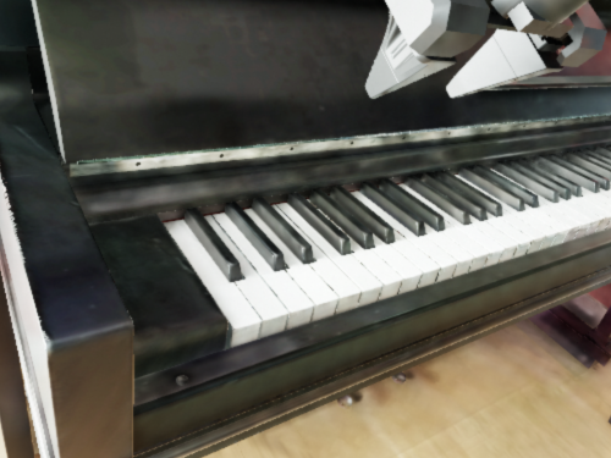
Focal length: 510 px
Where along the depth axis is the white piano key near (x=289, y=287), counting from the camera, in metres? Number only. 0.410
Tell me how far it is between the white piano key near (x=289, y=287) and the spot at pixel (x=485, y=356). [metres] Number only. 1.247
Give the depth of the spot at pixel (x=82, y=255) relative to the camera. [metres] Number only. 0.306
